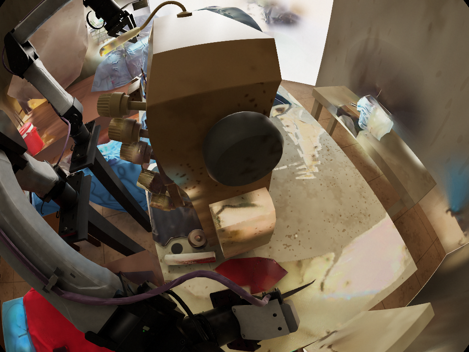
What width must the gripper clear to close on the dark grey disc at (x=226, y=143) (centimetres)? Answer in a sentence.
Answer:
A gripper closing on the dark grey disc at (x=226, y=143) needs an opening of about 6.9cm.
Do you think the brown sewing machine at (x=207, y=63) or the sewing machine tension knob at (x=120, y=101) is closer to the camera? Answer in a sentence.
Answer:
In this photo, of the brown sewing machine at (x=207, y=63) and the sewing machine tension knob at (x=120, y=101), the one closer to the camera is the brown sewing machine.
